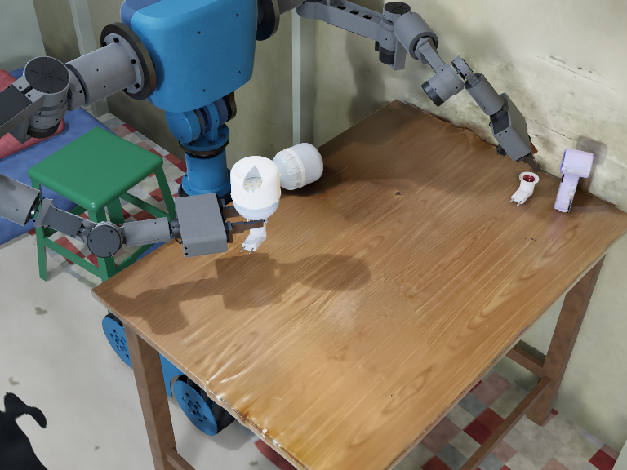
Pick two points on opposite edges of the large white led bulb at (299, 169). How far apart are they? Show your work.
Physical size: about 9.3 cm
Endpoints: (292, 146), (305, 185)
Size in the image = sqrt((305 - 292)^2 + (185 - 146)^2) = 41 px
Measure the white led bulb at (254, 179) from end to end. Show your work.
Physical size: about 12.3 cm
Endpoints: (254, 155), (256, 220)
Size in the image = sqrt((256 - 254)^2 + (220 - 155)^2) = 65 px
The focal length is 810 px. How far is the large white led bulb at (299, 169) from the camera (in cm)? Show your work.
Distance = focal length * physical size / size in the image = 810 * 9.3 / 41 = 183.7 cm
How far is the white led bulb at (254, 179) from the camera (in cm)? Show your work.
Distance = focal length * physical size / size in the image = 810 * 12.3 / 65 = 153.3 cm
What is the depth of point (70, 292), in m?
2.716
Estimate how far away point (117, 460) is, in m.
2.247
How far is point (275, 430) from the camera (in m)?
1.418
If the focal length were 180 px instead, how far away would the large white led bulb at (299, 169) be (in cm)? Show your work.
Distance = focal length * physical size / size in the image = 180 * 9.3 / 41 = 40.8 cm
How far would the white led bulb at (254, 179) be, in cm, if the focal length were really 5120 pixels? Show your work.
Distance = focal length * physical size / size in the image = 5120 * 12.3 / 65 = 968.9 cm
